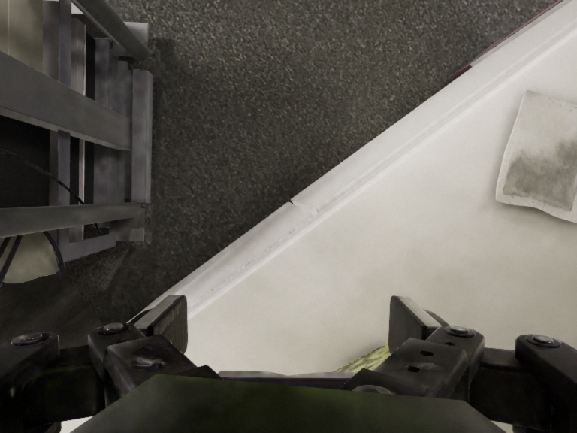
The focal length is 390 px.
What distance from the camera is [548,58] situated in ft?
0.879

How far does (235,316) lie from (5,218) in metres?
0.437

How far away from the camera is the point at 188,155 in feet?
3.771

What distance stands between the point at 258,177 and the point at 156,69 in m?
0.432

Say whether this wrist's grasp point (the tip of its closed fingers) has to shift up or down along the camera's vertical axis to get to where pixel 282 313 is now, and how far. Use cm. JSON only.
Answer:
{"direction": "down", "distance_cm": 2.8}

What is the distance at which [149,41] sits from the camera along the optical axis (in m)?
1.129

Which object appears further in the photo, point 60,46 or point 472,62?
point 472,62

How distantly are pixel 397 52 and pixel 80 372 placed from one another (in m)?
1.241

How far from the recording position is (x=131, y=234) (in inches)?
42.04

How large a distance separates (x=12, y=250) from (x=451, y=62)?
3.912ft

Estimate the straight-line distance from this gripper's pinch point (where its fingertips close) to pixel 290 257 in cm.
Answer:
11.2

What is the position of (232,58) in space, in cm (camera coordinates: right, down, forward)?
(-16.5, -46.6, 113.9)

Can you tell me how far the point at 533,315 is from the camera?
277mm

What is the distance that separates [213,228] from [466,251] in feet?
3.137

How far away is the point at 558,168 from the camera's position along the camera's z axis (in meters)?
0.265

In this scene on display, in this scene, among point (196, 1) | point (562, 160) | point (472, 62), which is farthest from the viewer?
point (196, 1)

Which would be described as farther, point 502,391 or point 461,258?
point 461,258

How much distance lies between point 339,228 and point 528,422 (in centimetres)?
18.3

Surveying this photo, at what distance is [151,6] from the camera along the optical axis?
3.689 feet

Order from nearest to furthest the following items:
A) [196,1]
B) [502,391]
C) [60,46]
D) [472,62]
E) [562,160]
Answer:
[502,391] < [562,160] < [60,46] < [472,62] < [196,1]

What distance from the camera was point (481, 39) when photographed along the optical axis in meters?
1.161

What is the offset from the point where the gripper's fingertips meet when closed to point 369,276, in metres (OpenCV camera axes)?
(0.057, 0.002, 0.114)

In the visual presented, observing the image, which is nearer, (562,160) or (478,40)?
(562,160)

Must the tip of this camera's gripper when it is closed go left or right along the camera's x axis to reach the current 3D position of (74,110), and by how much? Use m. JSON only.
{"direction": "left", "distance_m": 0.422}

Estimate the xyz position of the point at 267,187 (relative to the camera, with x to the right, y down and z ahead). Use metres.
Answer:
(-0.064, -0.087, 1.162)

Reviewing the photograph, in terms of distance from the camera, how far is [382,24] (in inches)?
45.22

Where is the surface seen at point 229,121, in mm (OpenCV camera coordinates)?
(-175, -282, 1148)
